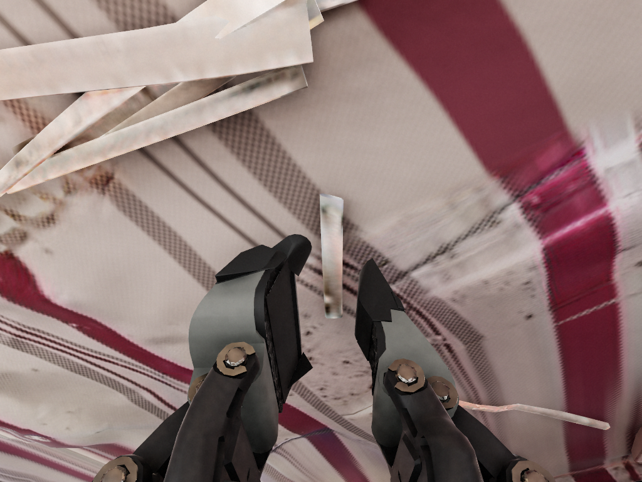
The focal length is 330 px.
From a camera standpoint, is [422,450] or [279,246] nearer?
[422,450]

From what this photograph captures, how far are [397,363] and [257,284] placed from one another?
41 millimetres

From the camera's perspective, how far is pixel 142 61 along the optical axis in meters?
0.079

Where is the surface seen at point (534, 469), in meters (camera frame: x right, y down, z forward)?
(0.045, 0.048, 0.069)

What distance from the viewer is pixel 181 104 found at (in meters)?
0.094

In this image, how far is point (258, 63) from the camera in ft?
0.255

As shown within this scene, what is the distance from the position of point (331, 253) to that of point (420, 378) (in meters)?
0.065

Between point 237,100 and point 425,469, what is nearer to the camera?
point 425,469

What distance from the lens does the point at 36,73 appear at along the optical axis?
0.268 feet

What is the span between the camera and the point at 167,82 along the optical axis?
82mm

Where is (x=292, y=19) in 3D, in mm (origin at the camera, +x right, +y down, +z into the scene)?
(-6, -49, 72)

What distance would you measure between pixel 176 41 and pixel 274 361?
9.0 centimetres

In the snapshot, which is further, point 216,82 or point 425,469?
point 216,82

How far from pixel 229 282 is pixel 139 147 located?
0.159 feet

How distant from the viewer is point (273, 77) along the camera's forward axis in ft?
0.266

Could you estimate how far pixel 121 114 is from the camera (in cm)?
10.2

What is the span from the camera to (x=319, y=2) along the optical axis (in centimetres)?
8.3
